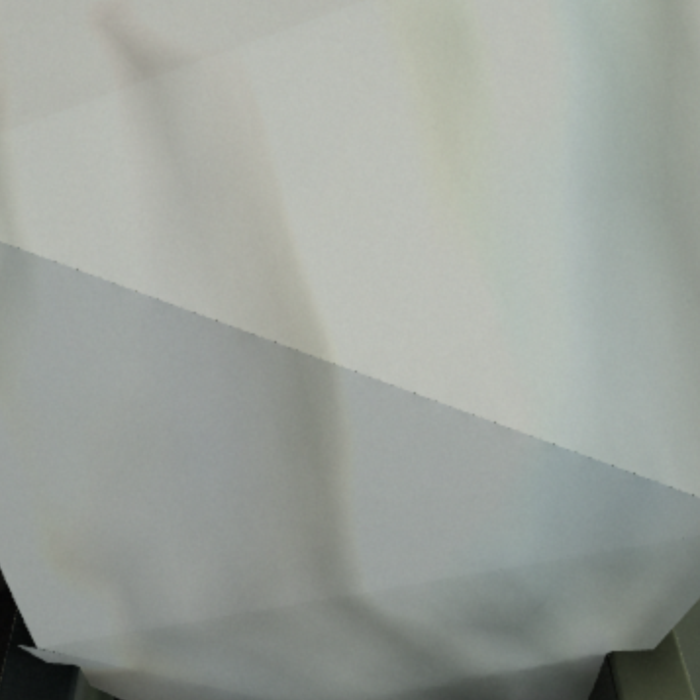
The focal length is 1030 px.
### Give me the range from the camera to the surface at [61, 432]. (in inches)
Estimated at 3.2 in.

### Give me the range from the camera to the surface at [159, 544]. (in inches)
Estimated at 3.4 in.

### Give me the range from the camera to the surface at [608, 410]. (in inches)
Estimated at 3.3 in.

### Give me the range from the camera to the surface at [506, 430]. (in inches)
Estimated at 3.2 in.

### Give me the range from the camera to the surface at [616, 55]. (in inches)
Estimated at 3.6 in.

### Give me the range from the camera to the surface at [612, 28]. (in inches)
Estimated at 3.7 in.

